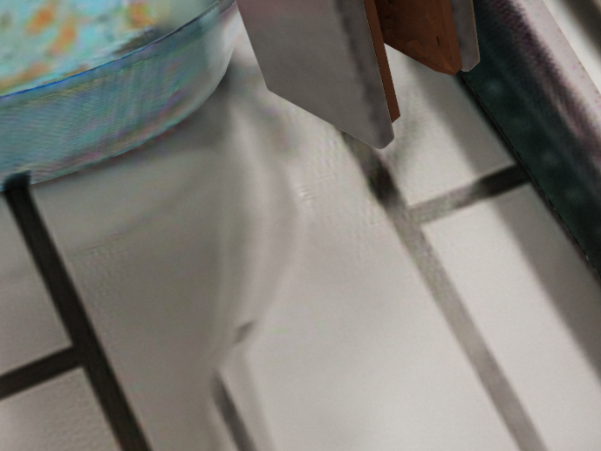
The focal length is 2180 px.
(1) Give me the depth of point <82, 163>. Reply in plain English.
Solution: Along the camera's viewing axis, point <82, 163> is 45.6 centimetres out.
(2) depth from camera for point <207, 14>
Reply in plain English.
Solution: Point <207, 14> appears at a camera distance of 42.4 centimetres.
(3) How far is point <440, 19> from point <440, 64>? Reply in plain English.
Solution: The Euclidean distance from point <440, 19> to point <440, 64> measures 1.1 centimetres.
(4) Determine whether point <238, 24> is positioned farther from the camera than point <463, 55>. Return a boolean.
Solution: True
